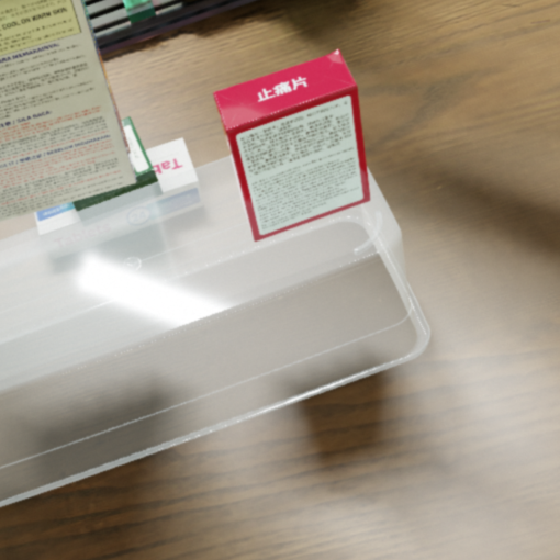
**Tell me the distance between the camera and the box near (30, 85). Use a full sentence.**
The distance from the camera to the box near (30, 85) is 50.6 centimetres.

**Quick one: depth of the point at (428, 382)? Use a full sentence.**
The distance between the lens and the point at (428, 382) is 61.6 centimetres.

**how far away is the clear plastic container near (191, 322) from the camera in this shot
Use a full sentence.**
From the viewpoint of this photo, the clear plastic container near (191, 322) is 54.6 centimetres away.

